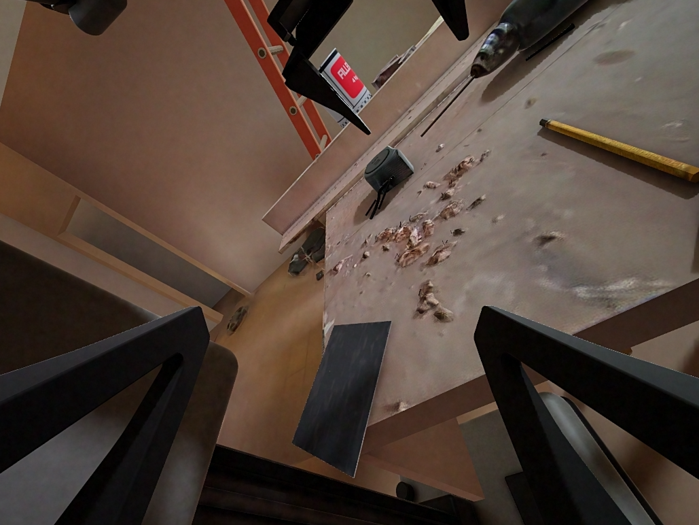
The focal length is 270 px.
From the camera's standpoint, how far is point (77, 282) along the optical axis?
190 millimetres

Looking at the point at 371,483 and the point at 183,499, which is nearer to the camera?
the point at 183,499

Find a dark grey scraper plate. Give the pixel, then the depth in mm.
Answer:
(341, 431), 231 mm

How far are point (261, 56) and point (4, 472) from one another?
142.4 cm

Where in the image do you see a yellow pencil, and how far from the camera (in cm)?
(628, 153), 19.3 cm

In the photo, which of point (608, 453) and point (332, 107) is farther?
point (608, 453)

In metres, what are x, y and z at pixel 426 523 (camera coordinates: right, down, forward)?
(0.136, 0.467, 0.485)

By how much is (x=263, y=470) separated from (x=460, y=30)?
47.1 cm

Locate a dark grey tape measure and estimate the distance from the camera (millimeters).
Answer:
[390,164], 416 millimeters

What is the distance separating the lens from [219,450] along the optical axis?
0.294 m

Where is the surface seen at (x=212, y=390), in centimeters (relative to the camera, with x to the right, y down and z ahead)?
(-11.4, 10.5, 21.5)

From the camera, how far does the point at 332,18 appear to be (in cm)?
20.3

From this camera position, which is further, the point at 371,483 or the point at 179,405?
the point at 371,483

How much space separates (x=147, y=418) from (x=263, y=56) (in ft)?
4.740

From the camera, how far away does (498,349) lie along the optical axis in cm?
7.8

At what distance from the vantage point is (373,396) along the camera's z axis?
23.0cm

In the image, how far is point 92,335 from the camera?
6.97 inches

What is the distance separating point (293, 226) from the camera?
72.7 centimetres

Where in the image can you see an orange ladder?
(244, 25)

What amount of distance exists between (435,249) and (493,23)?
0.533 metres

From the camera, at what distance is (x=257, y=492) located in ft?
1.022
